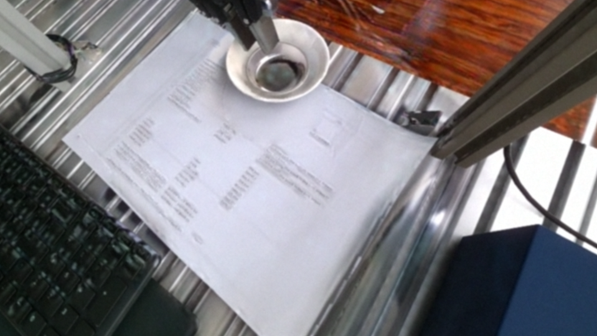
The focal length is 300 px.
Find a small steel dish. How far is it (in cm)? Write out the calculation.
Location: (261, 72)
Endpoints: (246, 77), (308, 60)
Size in the image = sqrt((308 - 246)**2 + (77 - 60)**2) = 64 px
Real size ~ 6.4 cm
Depth = focal length * real size / size in the image = 300 * 6.4 / 64 = 30.0 cm
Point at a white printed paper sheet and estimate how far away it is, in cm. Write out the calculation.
Location: (224, 210)
Endpoints: (114, 89), (367, 248)
Size in the image = sqrt((367 - 114)**2 + (248 - 89)**2) = 299 px
Real size ~ 30.2 cm
Depth = focal length * real size / size in the image = 300 * 30.2 / 299 = 30.3 cm
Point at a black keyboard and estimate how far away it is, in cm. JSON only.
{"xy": [26, 243], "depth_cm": 27.0}
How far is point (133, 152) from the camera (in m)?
0.311
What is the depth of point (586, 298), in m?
0.153
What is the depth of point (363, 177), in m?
0.271
